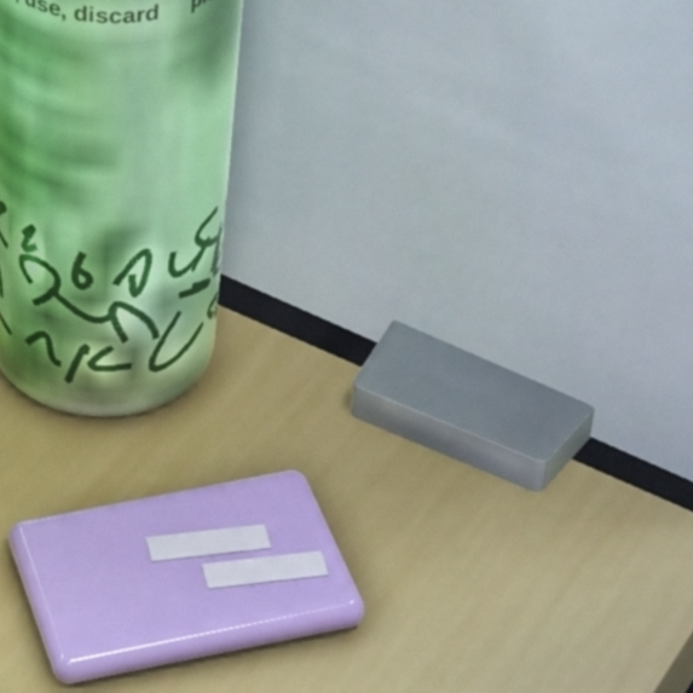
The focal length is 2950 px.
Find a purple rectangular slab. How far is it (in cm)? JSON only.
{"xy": [257, 576], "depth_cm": 71.9}
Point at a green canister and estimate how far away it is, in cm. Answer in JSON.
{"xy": [91, 96], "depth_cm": 70.4}
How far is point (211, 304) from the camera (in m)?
0.771
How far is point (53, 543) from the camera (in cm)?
72.9
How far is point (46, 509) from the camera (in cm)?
75.1
